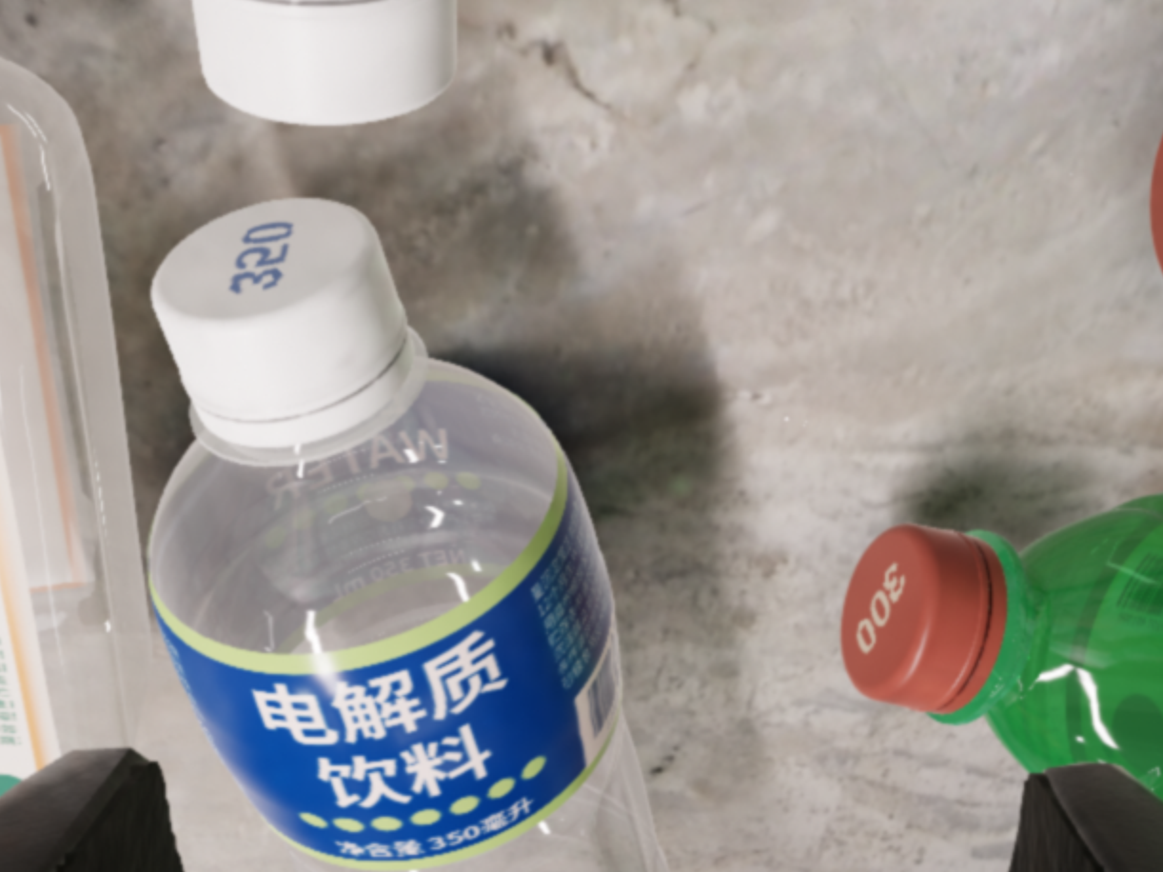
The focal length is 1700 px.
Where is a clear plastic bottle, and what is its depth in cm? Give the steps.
Position in the image: (425, 735)
Opposite edges: (243, 792), (620, 663)
Size in pixels = √((620 - 243)² + (792 - 663)²) = 398 px
Physical size ≈ 5.8 cm
Depth = focal length × physical size / size in pixels = 1700 × 5.8 / 398 = 24.8 cm
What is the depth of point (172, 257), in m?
0.216
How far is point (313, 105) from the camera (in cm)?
18.6
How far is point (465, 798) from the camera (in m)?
0.239
